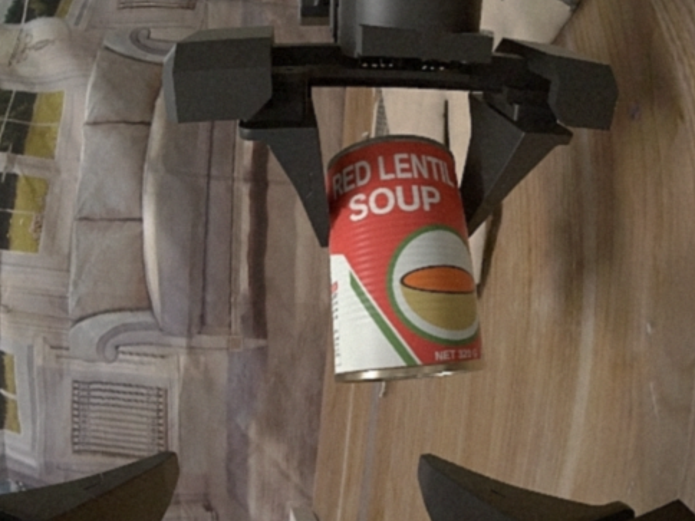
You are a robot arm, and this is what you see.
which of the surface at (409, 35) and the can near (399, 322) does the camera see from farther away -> I'd go with the can near (399, 322).
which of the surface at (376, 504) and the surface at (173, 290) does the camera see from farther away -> I'd go with the surface at (173, 290).
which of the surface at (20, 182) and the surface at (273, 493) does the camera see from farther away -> I'd go with the surface at (273, 493).
